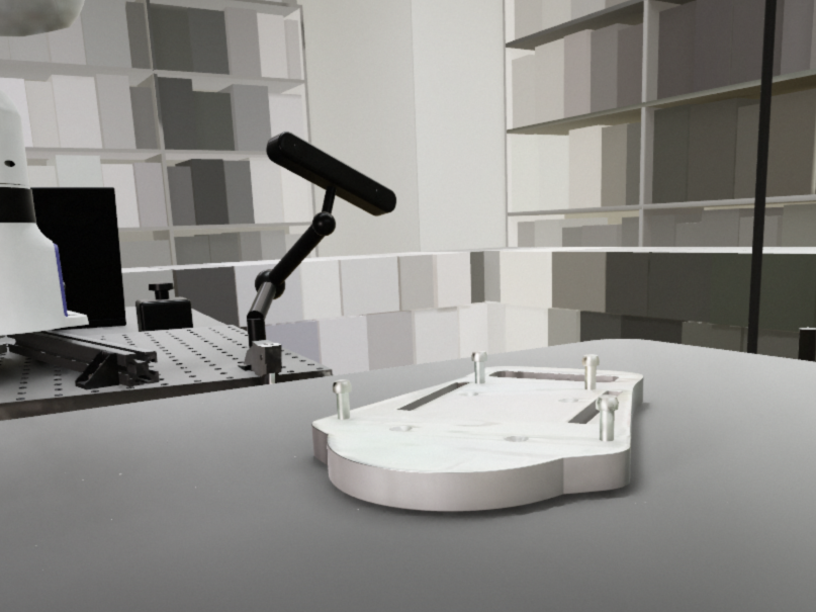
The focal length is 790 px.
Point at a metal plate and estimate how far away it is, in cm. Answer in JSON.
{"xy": [524, 452], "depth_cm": 39.8}
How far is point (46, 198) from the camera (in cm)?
128.0
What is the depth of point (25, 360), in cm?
91.7
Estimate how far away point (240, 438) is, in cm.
52.7
